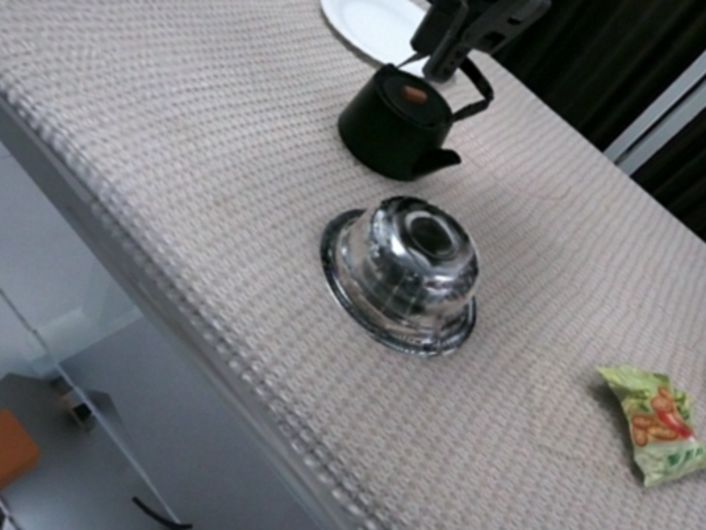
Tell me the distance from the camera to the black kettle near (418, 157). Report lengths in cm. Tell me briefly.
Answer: 48.3 centimeters.
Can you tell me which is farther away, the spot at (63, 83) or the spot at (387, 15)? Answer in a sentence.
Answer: The spot at (387, 15) is the more distant one.
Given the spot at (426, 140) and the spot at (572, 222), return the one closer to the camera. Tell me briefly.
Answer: The spot at (426, 140), I think.
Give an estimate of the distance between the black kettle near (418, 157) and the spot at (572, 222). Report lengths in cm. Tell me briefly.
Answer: Just about 21.2 centimeters.
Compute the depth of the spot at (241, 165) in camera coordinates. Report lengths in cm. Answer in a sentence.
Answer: It's about 41.8 centimeters away.
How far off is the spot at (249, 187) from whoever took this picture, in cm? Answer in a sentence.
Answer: It's about 40.6 centimeters away.
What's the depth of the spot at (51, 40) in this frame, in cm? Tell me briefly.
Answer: Estimated at 41.0 centimeters.
